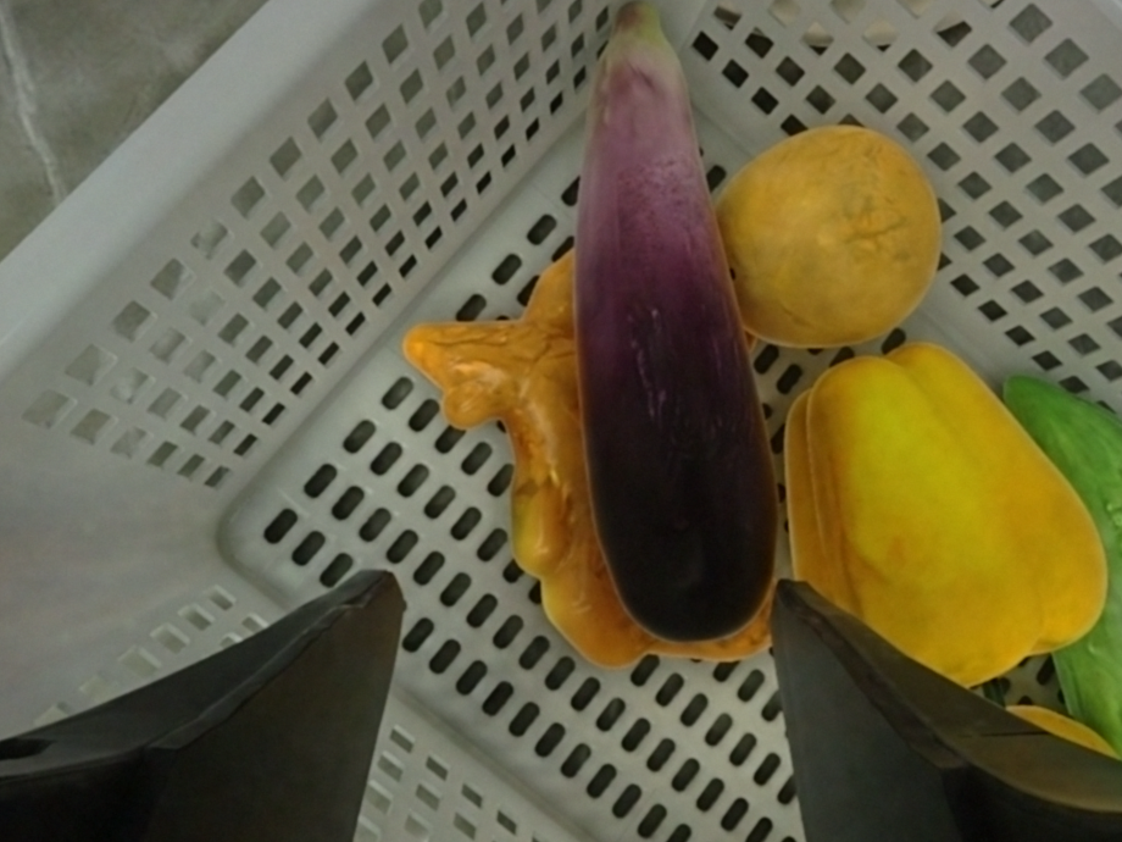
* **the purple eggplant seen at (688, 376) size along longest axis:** 16.2 centimeters.
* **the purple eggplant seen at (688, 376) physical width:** 4.0 centimeters.
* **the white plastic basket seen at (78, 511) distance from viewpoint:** 18.6 centimeters.
